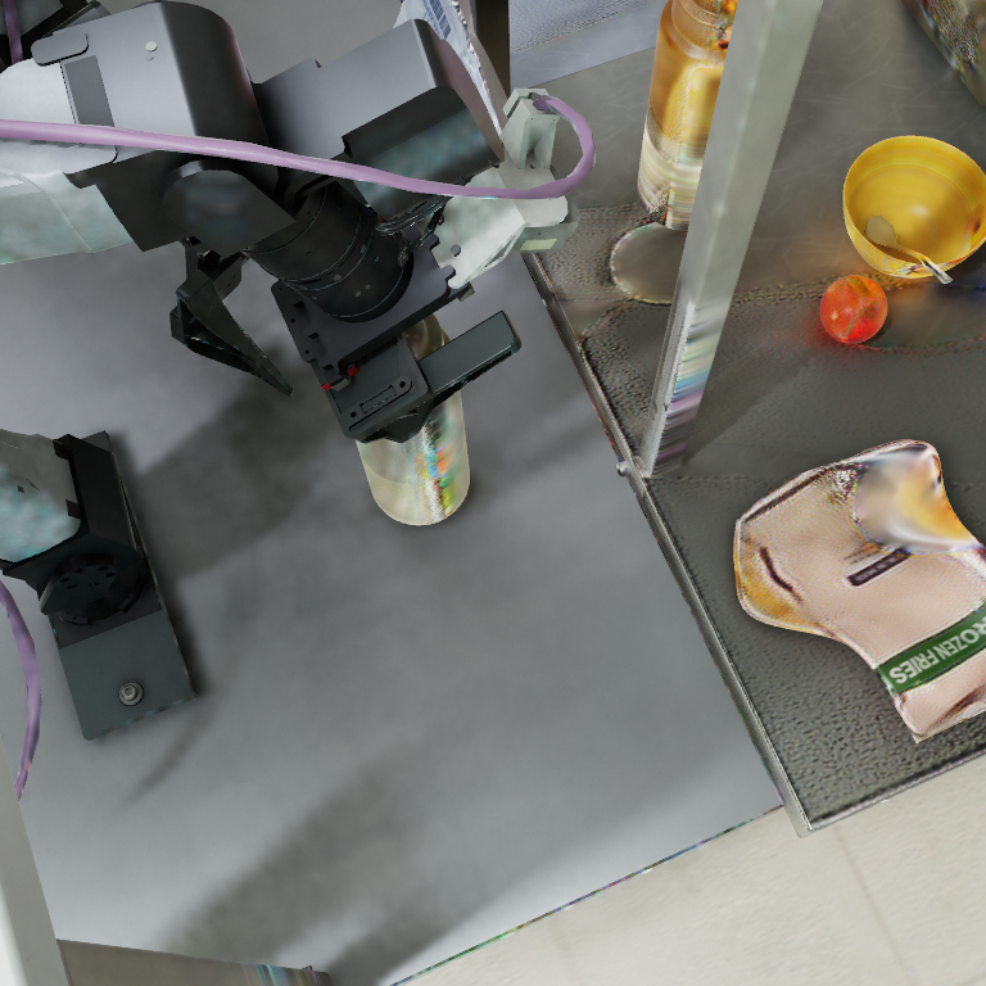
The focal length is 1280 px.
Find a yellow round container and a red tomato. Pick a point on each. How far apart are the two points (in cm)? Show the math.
Yellow round container: at (942, 204), depth ≈ 98.8 cm
Red tomato: at (854, 316), depth ≈ 92.7 cm
Gap in the image plane ≈ 12.5 cm
Depth gap = 98.8 - 92.7 = 6.1 cm
Distance = √(gap in the image plane² + depth gap²) = √(12.5² + 6.1²) = 13.9 cm
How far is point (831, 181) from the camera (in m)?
1.014
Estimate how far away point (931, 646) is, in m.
0.848
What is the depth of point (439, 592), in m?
0.899
